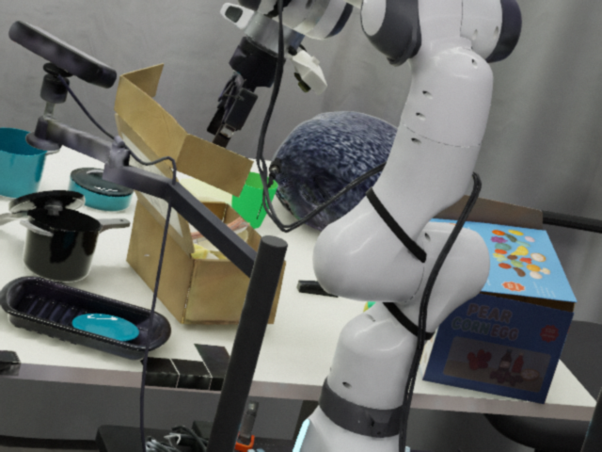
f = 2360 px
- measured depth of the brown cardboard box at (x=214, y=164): 3.46 meters
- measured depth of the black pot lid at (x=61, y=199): 3.67 meters
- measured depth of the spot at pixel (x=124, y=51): 4.47 meters
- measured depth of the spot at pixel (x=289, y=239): 4.05 meters
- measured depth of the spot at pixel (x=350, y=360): 3.15 meters
